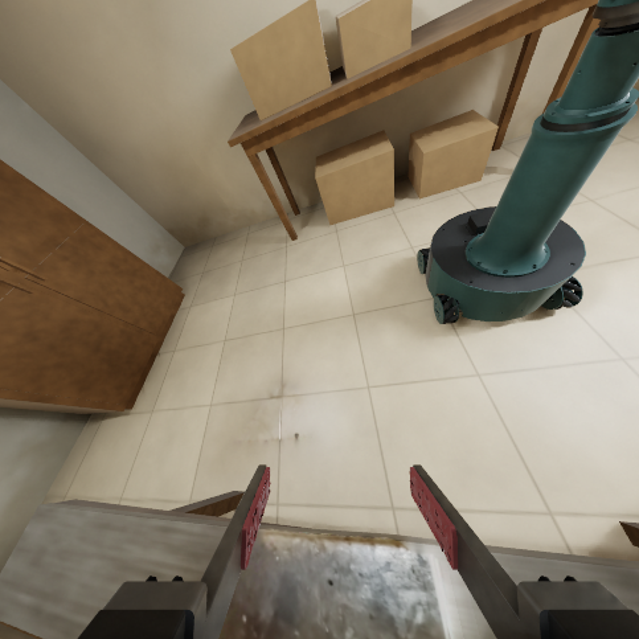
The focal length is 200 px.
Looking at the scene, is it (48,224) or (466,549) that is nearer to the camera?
(466,549)

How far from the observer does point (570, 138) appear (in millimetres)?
409

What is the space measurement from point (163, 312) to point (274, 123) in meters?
1.507

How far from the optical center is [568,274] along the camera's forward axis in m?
0.646

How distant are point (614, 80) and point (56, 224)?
2.138 m

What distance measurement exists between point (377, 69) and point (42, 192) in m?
1.840

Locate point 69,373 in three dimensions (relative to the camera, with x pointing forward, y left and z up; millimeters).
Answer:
(1076, 1312, -272)

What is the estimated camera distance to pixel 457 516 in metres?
0.093

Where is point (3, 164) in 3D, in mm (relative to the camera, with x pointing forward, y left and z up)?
(955, 1537, 770)

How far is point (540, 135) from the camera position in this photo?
442 mm

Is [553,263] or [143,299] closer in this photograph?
[553,263]

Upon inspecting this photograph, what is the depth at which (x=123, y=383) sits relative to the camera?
1289mm

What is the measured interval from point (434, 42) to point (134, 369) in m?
2.361

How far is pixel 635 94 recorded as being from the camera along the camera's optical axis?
14.57 inches

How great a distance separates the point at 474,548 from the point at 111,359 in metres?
1.774

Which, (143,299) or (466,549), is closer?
(466,549)

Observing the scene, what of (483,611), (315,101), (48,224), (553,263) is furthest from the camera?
(48,224)

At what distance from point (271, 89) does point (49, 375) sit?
1.833 m

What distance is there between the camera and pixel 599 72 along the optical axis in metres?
0.347

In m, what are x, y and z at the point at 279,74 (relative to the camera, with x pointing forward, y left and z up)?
(0.935, 0.189, 1.232)

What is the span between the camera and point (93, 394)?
45.38 inches

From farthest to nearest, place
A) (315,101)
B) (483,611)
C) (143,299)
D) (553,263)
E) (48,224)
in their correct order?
1. (143,299)
2. (48,224)
3. (315,101)
4. (553,263)
5. (483,611)

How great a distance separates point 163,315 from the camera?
1.576 metres
